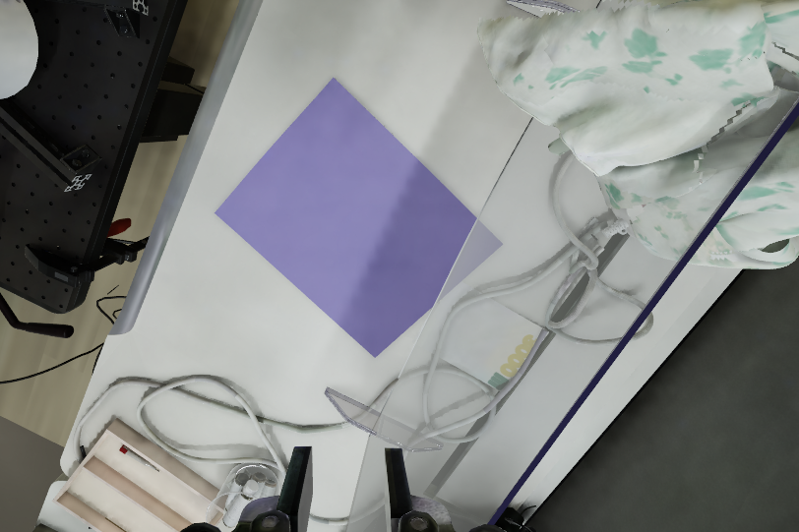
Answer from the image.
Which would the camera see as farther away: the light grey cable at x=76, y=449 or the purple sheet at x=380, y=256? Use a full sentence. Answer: From the camera's viewpoint, the farther of the light grey cable at x=76, y=449 and the purple sheet at x=380, y=256 is the light grey cable.
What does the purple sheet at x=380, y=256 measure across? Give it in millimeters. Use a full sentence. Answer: The real width of the purple sheet at x=380, y=256 is 319 mm.
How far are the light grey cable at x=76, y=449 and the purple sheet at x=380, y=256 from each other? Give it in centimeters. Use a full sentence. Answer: The estimated distance from the purple sheet at x=380, y=256 to the light grey cable at x=76, y=449 is 65.7 cm.
